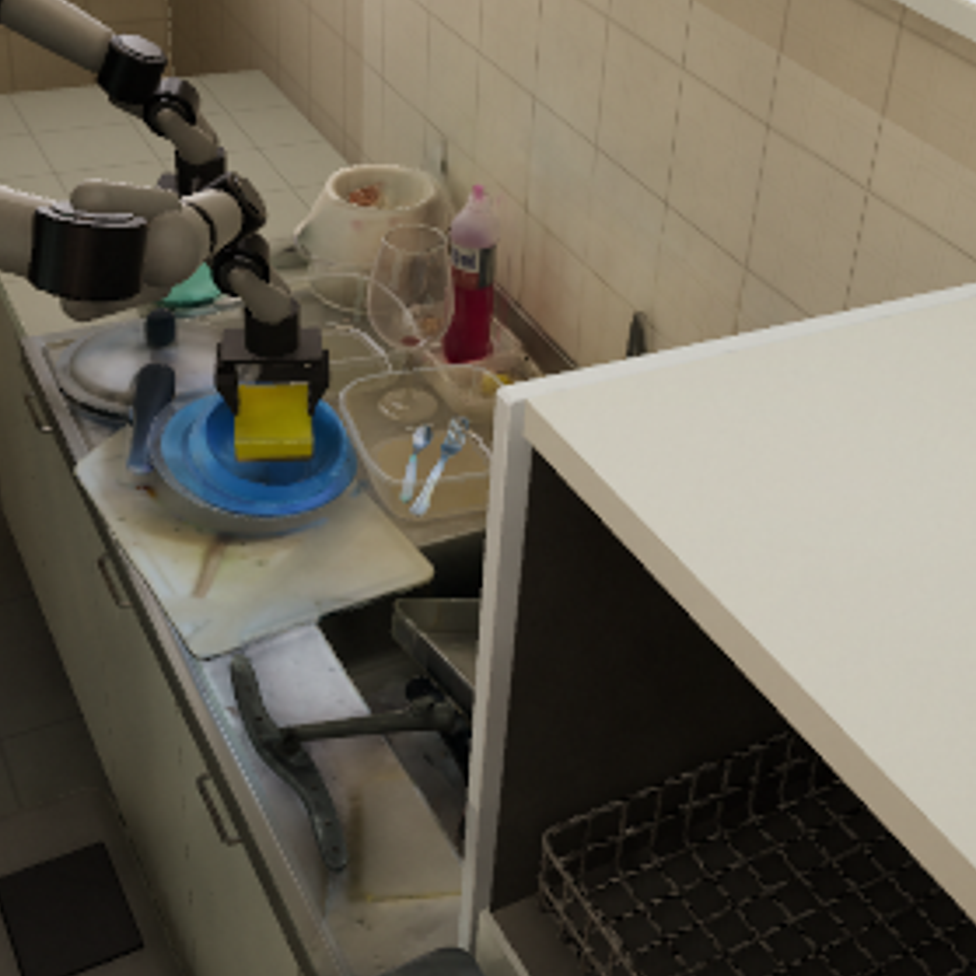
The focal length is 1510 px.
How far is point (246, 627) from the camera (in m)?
1.53
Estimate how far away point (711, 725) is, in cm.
110.5
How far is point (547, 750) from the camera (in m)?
1.01
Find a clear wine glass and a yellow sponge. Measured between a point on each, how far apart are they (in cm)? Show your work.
Clear wine glass: pixel (411, 260), depth ~ 177.3 cm
Yellow sponge: pixel (260, 425), depth ~ 162.3 cm
Offset across the image ~ 22.7 cm
Depth offset = 177.3 - 162.3 = 15.0 cm
Distance = sqrt(offset across the image**2 + depth offset**2) = sqrt(22.7**2 + 15.0**2) = 27.2 cm
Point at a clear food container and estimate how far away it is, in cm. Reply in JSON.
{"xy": [407, 407], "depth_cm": 186.5}
